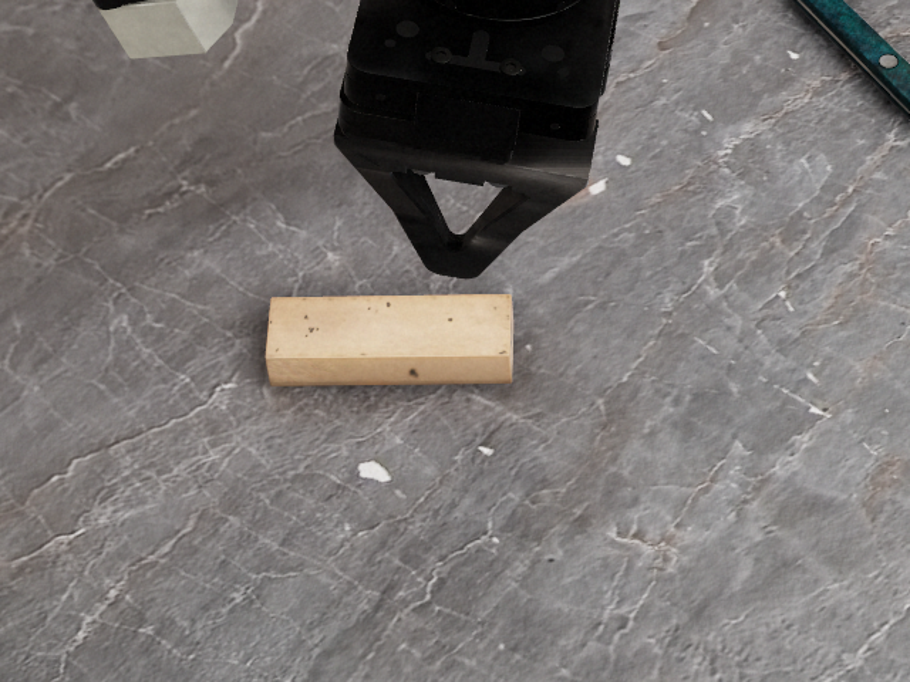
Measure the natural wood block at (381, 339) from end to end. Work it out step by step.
Real size ≈ 7.5 cm
Edges: (267, 341), (513, 338)
Apparent size = √((513 - 267)² + (341 - 338)²) = 246 px
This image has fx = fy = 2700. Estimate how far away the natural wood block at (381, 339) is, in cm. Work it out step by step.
Depth = focal length × real size / apparent size = 2700 × 7.5 / 246 = 82.3 cm
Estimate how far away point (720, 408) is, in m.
0.820
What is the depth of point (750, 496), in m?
0.799
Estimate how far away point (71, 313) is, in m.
0.859
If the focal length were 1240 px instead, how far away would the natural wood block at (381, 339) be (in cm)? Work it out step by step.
Depth = focal length × real size / apparent size = 1240 × 7.5 / 246 = 37.8 cm
